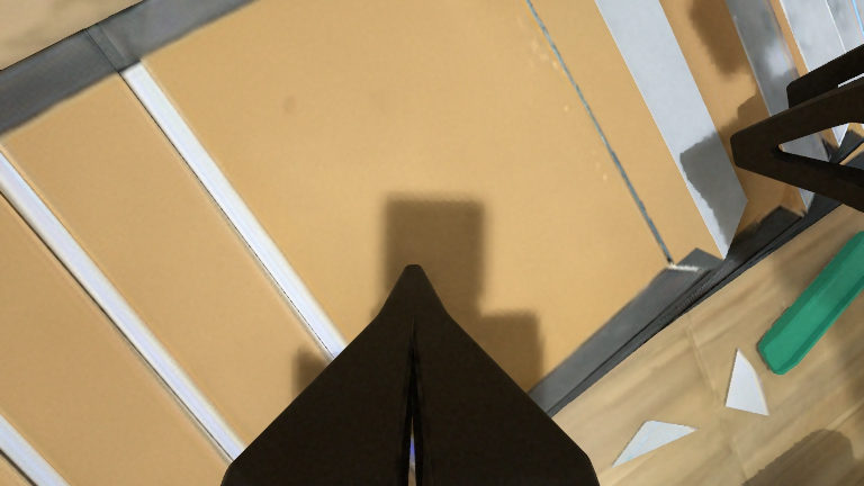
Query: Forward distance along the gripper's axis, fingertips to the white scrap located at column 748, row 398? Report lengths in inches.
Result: ~1.2 in
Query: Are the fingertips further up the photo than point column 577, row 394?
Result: Yep
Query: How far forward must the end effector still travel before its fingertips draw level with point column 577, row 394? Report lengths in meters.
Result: ~0.012 m
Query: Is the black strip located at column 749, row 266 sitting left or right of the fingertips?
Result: Right
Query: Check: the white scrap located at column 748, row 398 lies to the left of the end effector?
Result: Nope
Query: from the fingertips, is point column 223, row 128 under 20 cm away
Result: Yep
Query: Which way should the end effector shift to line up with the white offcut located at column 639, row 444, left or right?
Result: Right
